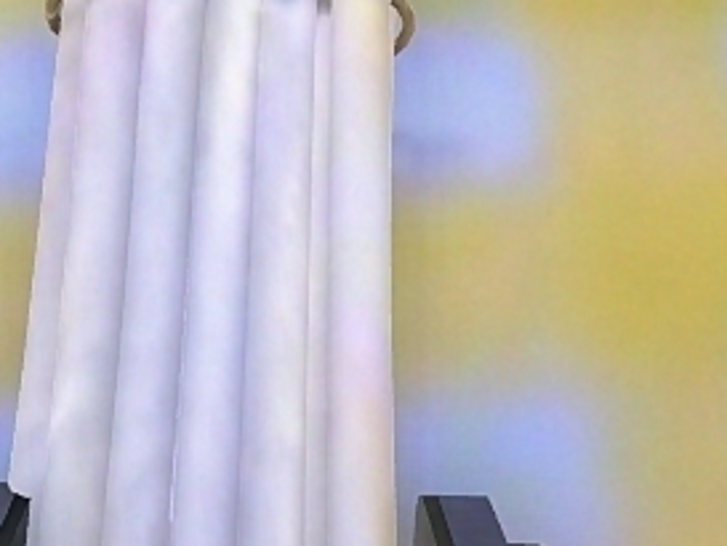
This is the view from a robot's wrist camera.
- I'd like the distance from the camera to the point at column 608, row 190.
1. 10.8 centimeters 2. 19.7 centimeters 3. 65.3 centimeters 4. 35.9 centimeters
- 2. 19.7 centimeters
- Which has more distance from the camera: the point at column 86, row 134 or the point at column 661, row 193?
1. the point at column 661, row 193 2. the point at column 86, row 134
- 1. the point at column 661, row 193
- Please estimate how far the point at column 661, row 193 lies from the point at column 419, row 246.
1. 3.2 centimeters 2. 1.8 centimeters
- 1. 3.2 centimeters
- hey which is further back, the point at column 680, row 217 or the point at column 352, row 400
1. the point at column 352, row 400 2. the point at column 680, row 217
- 2. the point at column 680, row 217
- What distance is there between the point at column 608, row 190 and the point at column 680, row 217?
- 0.9 centimeters
